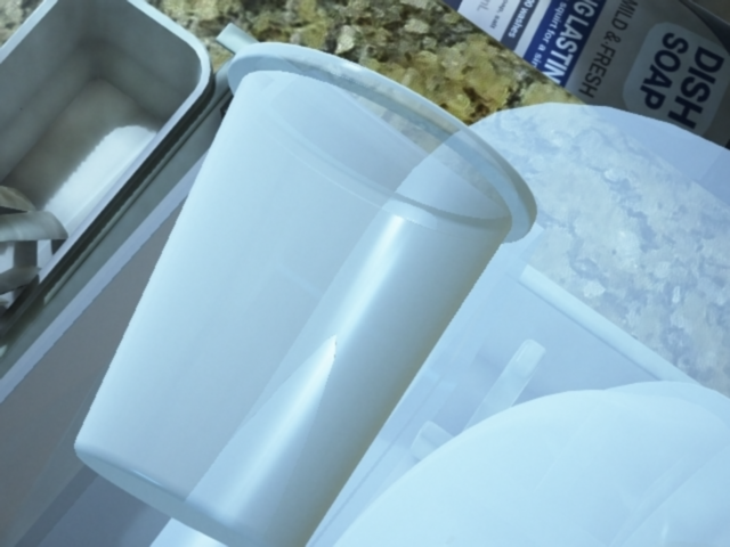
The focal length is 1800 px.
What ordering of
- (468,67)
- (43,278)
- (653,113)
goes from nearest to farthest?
(43,278) < (468,67) < (653,113)

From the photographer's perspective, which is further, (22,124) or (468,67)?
(468,67)

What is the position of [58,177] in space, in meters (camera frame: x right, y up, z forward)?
(-0.098, 0.031, 0.574)

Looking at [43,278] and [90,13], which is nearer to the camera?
[43,278]

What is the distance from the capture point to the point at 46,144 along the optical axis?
577mm

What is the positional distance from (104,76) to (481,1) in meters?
0.25

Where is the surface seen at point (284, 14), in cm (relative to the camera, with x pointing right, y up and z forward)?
(-3.0, 9.6, 66.5)

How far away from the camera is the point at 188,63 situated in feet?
1.83

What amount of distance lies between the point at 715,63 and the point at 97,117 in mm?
321

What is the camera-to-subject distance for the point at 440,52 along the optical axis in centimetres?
66.7

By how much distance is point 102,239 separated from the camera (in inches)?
20.85

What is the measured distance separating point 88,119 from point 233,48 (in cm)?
5.9

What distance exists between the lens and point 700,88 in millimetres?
783

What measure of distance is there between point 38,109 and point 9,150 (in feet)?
0.05

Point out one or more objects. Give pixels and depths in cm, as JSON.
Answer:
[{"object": "frosted cup", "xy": [329, 260], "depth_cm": 36.7}]

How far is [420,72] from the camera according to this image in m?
0.66

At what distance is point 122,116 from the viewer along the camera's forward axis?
58.4 cm

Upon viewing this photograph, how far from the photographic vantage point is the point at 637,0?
80.0 cm
